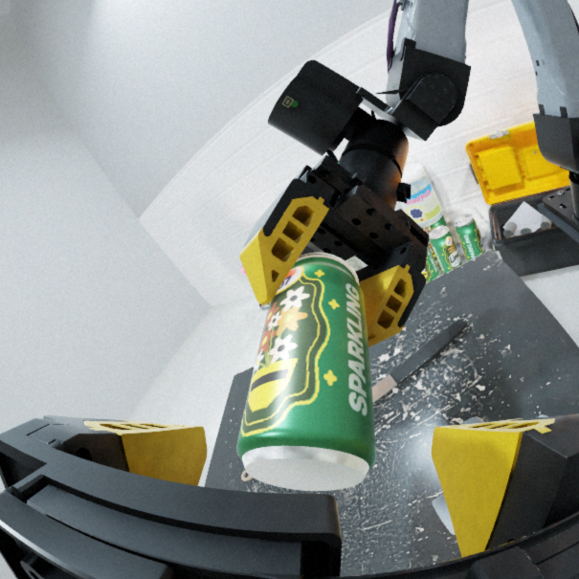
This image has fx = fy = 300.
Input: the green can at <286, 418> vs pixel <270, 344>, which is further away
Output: It's pixel <270, 344>.
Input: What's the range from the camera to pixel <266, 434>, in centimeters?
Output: The camera is 9.4 cm from pixel <266, 434>.
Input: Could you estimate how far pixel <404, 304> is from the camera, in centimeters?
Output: I'd estimate 18.5 cm.
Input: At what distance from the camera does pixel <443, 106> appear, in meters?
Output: Roughly 0.178 m.
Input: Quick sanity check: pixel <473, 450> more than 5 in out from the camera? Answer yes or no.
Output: No.
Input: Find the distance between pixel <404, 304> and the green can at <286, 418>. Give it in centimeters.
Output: Straight line: 12.1 cm.
